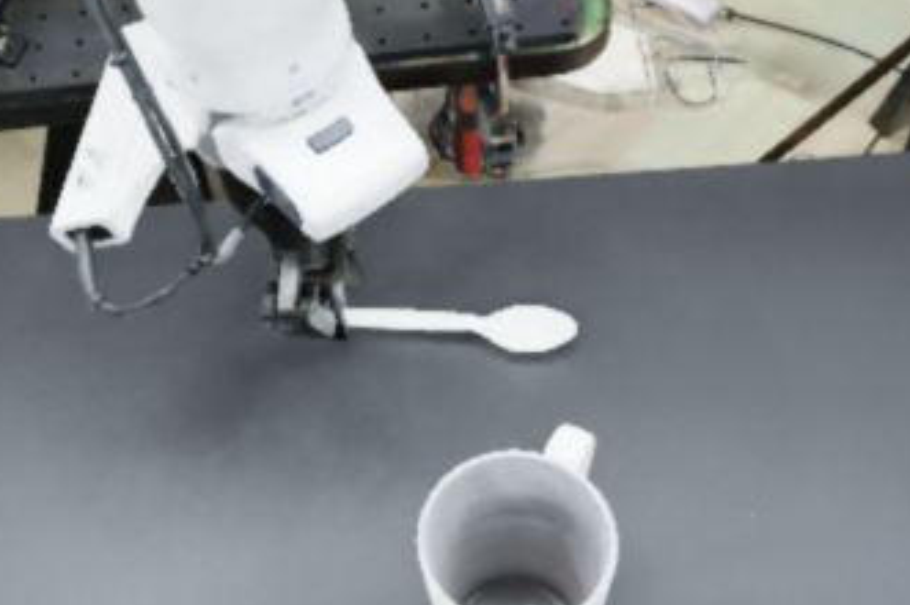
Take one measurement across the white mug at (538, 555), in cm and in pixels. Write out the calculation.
Physical span ~ 8.3 cm
Opposite edges: (426, 584), (615, 537)
Span in pixels = sqrt((615 - 426)**2 + (584 - 537)**2) = 195 px
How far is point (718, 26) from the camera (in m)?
1.866
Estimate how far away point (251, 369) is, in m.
0.771
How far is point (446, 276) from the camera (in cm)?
78.8
